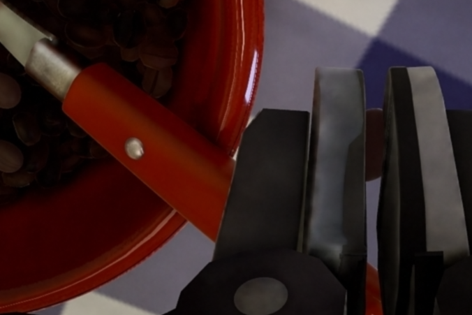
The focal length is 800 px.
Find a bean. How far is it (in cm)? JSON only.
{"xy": [3, 89], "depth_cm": 18.8}
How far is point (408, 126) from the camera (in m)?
0.083
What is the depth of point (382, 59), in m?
0.227
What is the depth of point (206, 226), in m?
0.167
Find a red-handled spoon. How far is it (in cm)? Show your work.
Position in the image: (190, 185)
Edges: (85, 131), (128, 80)
Apparent span = √((128 − 85)² + (131 − 80)²) = 67 px
Actual span ≈ 1.4 cm
Depth = focal length × actual span / apparent span = 800 × 1.4 / 67 = 16.7 cm
